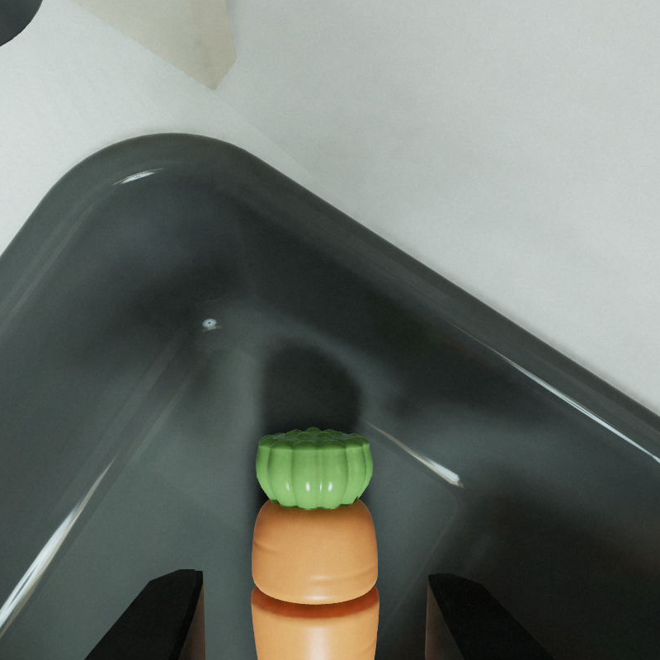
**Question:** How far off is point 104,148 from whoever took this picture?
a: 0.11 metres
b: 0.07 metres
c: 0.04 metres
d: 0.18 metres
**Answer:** a

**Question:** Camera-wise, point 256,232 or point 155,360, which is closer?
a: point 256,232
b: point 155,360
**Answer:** a

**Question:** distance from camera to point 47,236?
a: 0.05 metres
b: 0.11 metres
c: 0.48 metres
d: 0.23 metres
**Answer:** b

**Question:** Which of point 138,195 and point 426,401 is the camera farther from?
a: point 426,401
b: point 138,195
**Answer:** a

